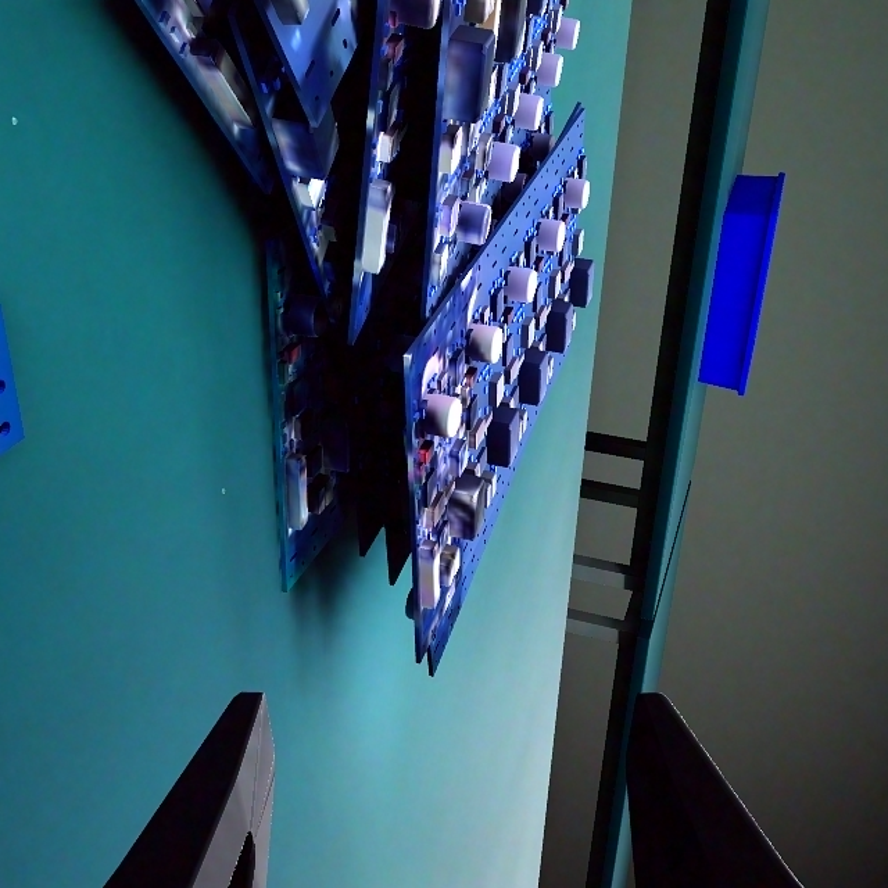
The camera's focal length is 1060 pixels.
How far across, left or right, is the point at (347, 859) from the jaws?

left 1.5 inches

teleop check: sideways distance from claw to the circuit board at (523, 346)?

right 1.0 inches

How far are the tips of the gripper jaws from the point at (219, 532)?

roughly 5.7 inches

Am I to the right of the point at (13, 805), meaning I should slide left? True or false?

true

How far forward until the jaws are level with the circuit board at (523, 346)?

roughly 8.8 inches

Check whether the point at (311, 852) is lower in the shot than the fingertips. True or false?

true

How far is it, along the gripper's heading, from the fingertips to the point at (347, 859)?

roughly 5.7 inches

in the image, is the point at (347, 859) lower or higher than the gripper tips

lower

